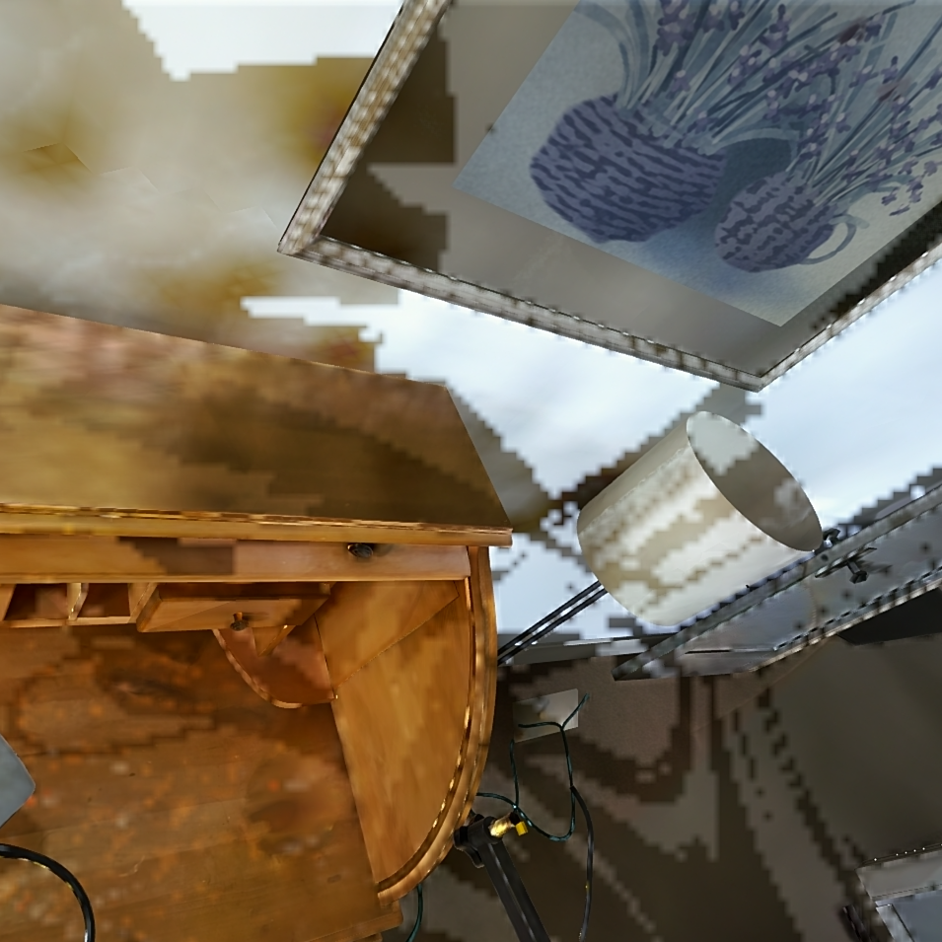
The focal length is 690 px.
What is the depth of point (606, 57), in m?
0.606
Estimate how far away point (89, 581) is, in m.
0.578
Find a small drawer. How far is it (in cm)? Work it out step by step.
Pixel: (218, 607)
Edges: (143, 608), (320, 606)
Size in the image = sqrt((320 - 143)**2 + (608 - 606)**2) = 177 px
Physical size ~ 21.2 cm
Depth = focal length * physical size / size in the image = 690 * 21.2 / 177 = 82.6 cm
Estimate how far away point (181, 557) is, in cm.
61.4
